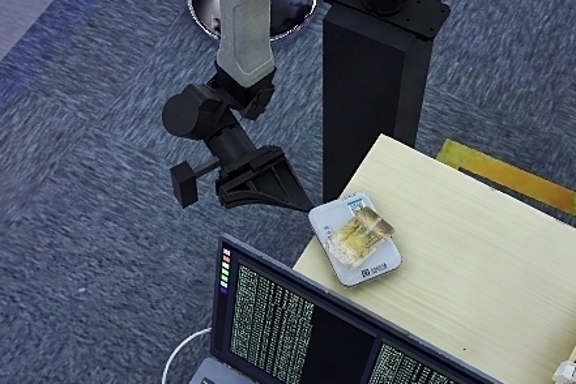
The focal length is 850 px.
Q: What does the card at (350,237) measure lengthwise?
A: around 84 mm
Q: Measure the width of the card at (350,237) from the image.
A: around 54 mm
Q: What's the distance between the card at (350,237) and the grey card reader at (374,264)?
A: around 48 mm
Q: What's the range from the camera to the card at (350,237)?
A: around 1130 mm
